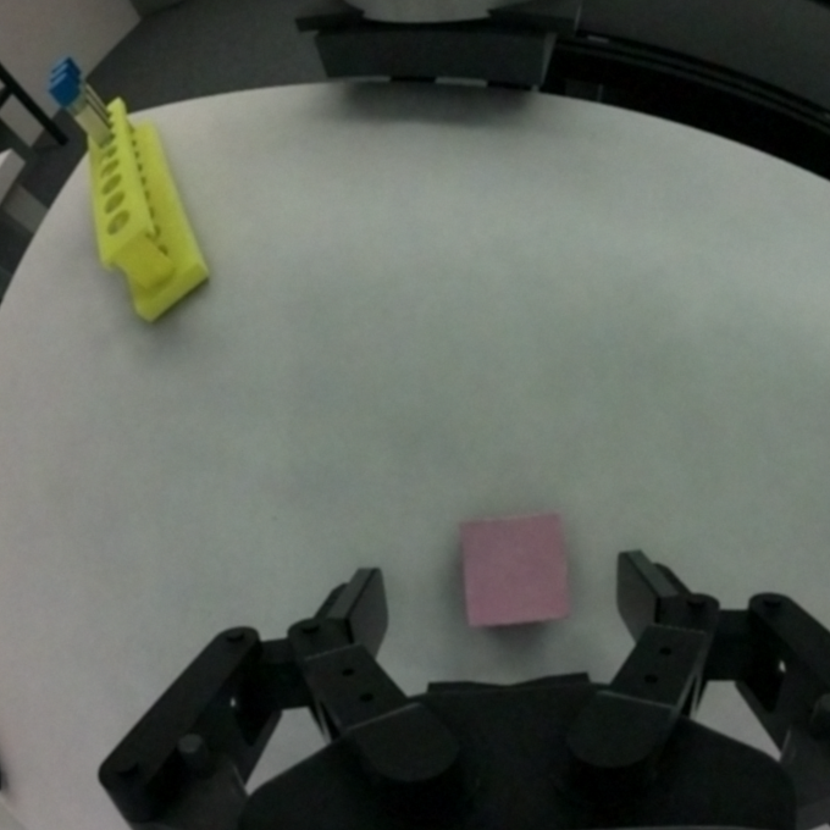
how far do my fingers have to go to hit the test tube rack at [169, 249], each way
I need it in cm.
Left: 18.1 cm, then up: 14.5 cm, then forward: 8.1 cm
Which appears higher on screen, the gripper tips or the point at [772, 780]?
The gripper tips
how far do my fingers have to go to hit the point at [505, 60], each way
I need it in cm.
Right: 0.6 cm, then up: 25.5 cm, then forward: 9.9 cm
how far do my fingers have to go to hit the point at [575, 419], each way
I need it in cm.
Right: 3.2 cm, then up: 4.9 cm, then forward: 5.4 cm
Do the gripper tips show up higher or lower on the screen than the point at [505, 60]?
Lower
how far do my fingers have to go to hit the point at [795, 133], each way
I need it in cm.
Right: 26.6 cm, then up: 29.7 cm, then forward: 18.7 cm
